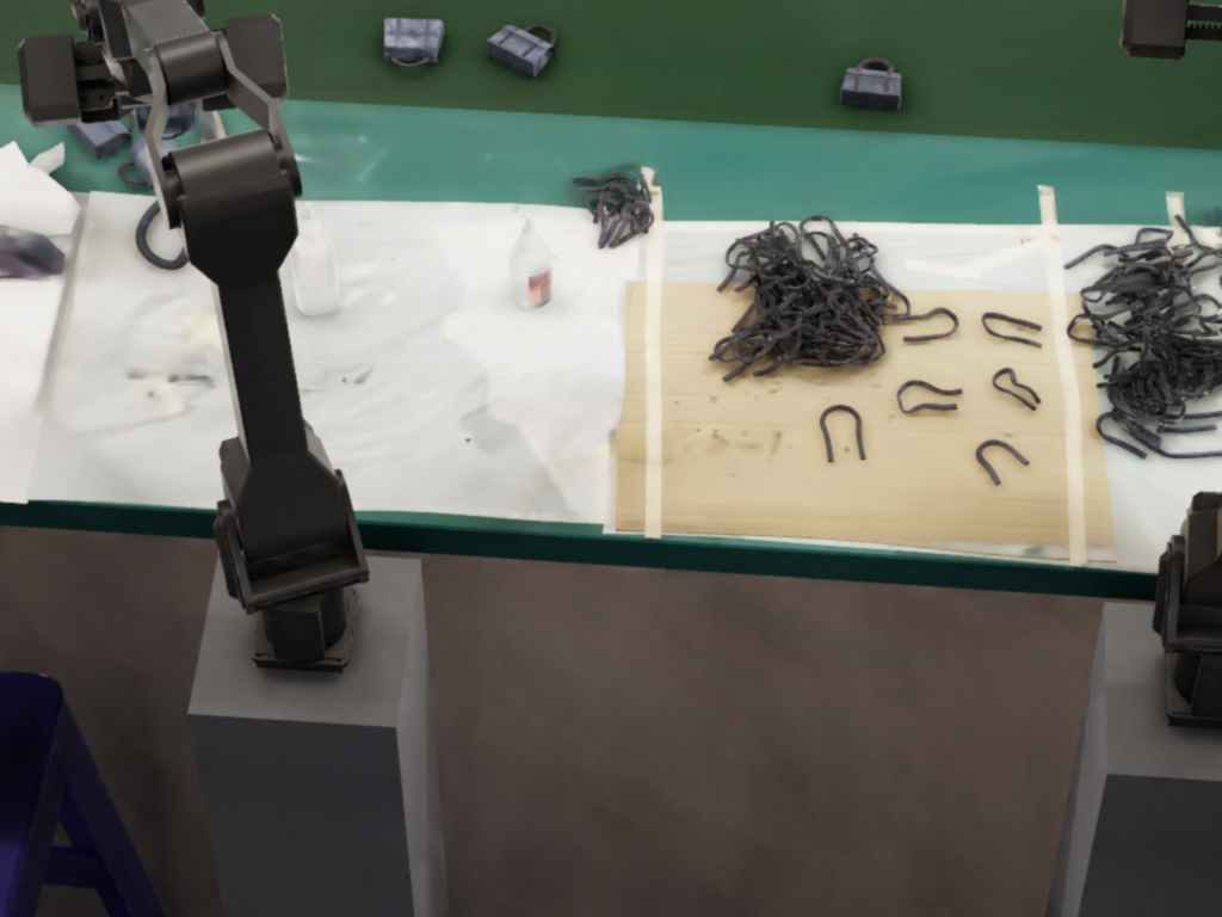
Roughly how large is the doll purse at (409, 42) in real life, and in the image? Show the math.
Real size ~ 4.5 cm
Endpoints: (384, 42), (441, 42)
Size in the image = 441 - 384 = 57 px
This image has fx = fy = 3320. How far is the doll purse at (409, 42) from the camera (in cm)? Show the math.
Distance = focal length * real size / size in the image = 3320 * 4.5 / 57 = 262.1 cm
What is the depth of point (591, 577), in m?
3.21
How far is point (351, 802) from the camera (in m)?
2.28
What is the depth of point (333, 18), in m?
2.63
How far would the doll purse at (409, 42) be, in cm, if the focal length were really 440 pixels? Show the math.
Distance = focal length * real size / size in the image = 440 * 4.5 / 57 = 34.7 cm
